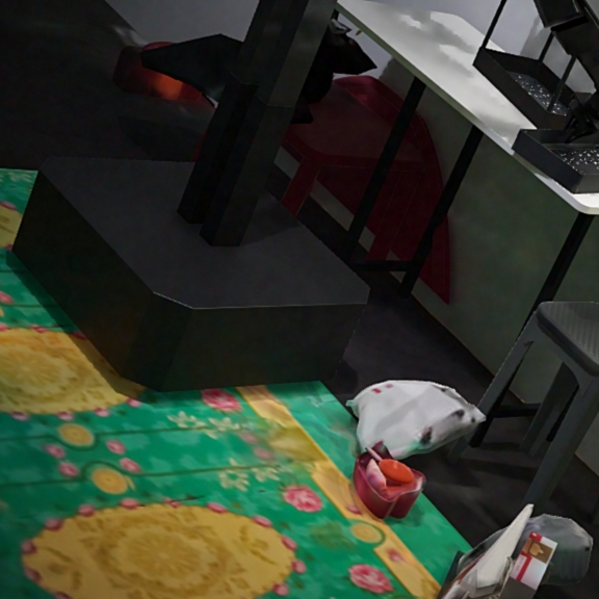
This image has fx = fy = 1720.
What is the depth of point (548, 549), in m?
3.31
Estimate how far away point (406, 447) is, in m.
3.71
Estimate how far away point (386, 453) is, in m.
3.67
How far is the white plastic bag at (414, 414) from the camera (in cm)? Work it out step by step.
True size ≈ 24.6 cm
Opposite edges: (356, 430), (466, 401)
Size in pixels = √((466 − 356)² + (430 − 401)²) = 114 px
Depth = focal length × true size ÷ size in pixels = 1720 × 24.6 ÷ 114 = 371.2 cm
